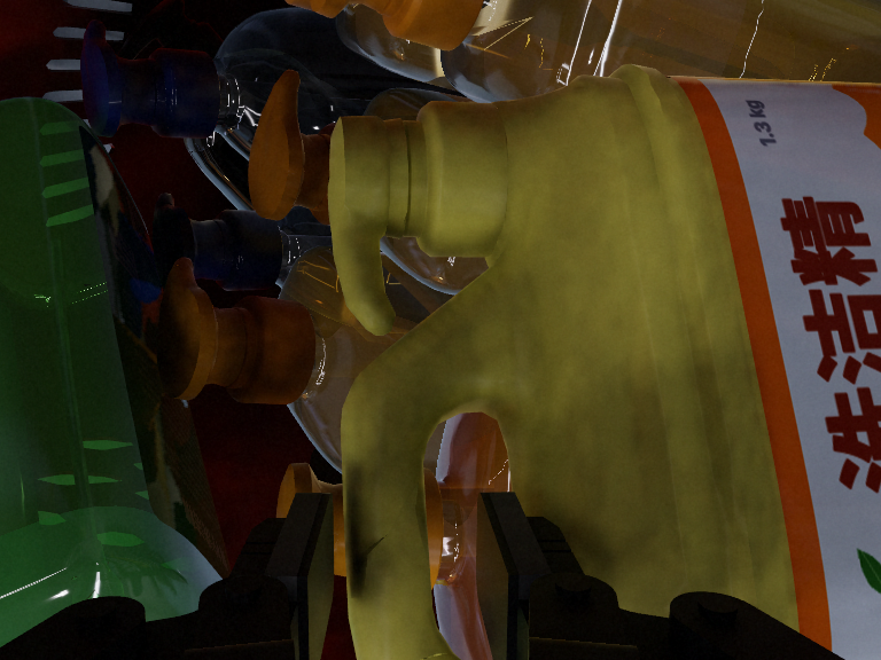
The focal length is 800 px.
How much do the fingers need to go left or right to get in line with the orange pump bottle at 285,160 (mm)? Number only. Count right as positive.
-37
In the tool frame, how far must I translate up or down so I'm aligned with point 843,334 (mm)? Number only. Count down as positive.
-41
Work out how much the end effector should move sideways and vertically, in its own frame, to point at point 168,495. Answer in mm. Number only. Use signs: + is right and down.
[-62, 12]
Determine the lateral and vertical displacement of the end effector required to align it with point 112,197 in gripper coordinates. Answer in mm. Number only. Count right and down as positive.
[-106, -65]
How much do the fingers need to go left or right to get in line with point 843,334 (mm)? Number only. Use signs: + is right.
84
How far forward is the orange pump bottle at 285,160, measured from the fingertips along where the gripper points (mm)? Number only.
120
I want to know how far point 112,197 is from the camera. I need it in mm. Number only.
297
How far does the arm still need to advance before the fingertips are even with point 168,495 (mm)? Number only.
61
